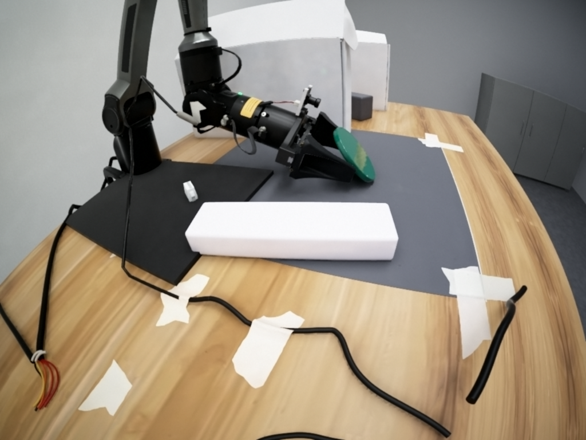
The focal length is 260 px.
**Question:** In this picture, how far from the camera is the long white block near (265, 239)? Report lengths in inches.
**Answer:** Around 8.8 in.

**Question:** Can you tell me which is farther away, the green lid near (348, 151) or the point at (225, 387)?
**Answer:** The green lid near (348, 151).

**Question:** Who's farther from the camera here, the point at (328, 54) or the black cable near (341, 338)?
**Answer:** The point at (328, 54).

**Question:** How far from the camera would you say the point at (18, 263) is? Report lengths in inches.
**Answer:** Around 15.2 in.

